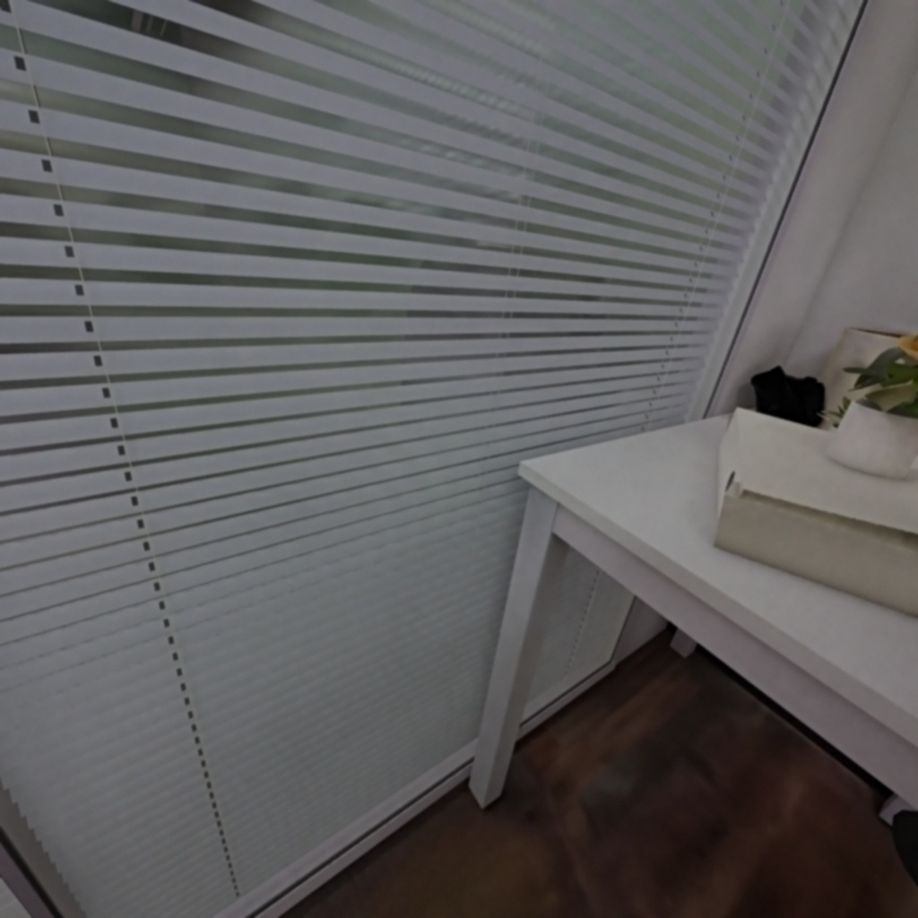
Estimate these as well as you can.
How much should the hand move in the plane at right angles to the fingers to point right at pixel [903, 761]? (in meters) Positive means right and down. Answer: (+0.317, +0.160)
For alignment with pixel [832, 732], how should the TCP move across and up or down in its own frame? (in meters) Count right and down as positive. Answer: (+0.296, +0.159)
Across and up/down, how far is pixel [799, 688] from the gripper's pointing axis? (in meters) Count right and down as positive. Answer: (+0.281, +0.130)
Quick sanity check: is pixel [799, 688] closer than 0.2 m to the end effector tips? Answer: Nope
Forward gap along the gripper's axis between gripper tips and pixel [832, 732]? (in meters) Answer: 0.286
